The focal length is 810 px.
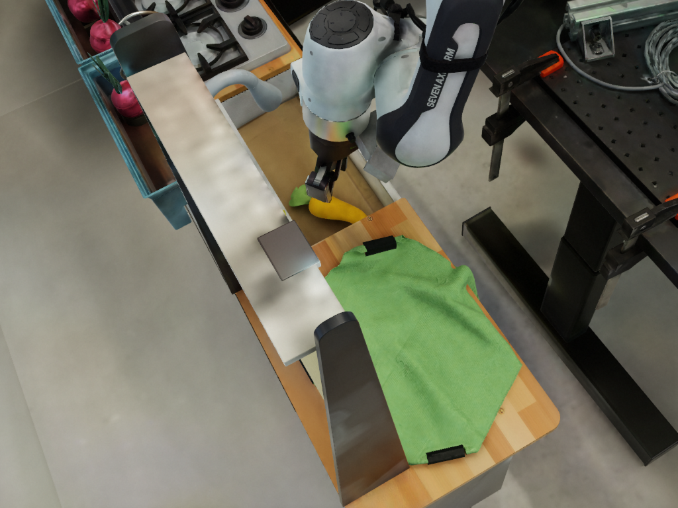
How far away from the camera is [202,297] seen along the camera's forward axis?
5.912 ft

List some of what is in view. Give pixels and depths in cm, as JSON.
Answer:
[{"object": "red radish", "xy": [130, 108], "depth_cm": 113.8}, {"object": "gray faucet", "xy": [273, 95], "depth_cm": 112.0}, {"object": "grey cable", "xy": [621, 87], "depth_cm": 105.6}]

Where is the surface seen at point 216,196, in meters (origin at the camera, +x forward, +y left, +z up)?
(0.668, 0.101, 0.048)

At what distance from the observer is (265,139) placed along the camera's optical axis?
4.545ft

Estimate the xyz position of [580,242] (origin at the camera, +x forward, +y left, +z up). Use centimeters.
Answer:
(132.3, -39.5, 1.9)

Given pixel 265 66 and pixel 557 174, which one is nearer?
pixel 265 66

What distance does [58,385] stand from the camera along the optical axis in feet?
5.706

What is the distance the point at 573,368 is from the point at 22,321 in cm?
120.1

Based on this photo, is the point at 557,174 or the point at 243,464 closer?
the point at 243,464

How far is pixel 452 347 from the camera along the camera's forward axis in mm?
1076

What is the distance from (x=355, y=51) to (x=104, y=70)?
383 mm

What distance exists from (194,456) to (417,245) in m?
0.759

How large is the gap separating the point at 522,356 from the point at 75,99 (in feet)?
4.293

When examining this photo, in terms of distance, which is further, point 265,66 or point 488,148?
point 488,148

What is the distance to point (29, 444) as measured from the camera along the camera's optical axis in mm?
1685

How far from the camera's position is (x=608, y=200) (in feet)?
3.299

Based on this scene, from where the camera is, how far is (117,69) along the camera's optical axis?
1.182 metres

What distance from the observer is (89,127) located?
2061 mm
